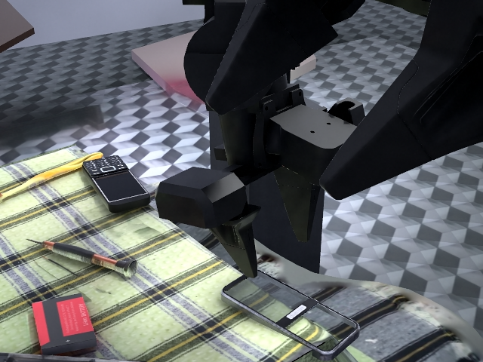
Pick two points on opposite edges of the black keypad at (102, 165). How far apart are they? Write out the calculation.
Real size ≈ 4.7 cm
Edges: (86, 169), (124, 162)
Size in the image = √((124 - 86)² + (169 - 162)²) = 39 px
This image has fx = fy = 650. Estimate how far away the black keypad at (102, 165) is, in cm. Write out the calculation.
Depth = focal length · real size / size in the image = 650 · 4.7 / 39 = 78.3 cm
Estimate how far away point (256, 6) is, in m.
0.290
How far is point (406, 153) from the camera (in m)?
0.218
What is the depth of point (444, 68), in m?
0.200
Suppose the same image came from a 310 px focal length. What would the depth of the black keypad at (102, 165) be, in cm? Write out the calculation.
Depth = focal length · real size / size in the image = 310 · 4.7 / 39 = 37.4 cm
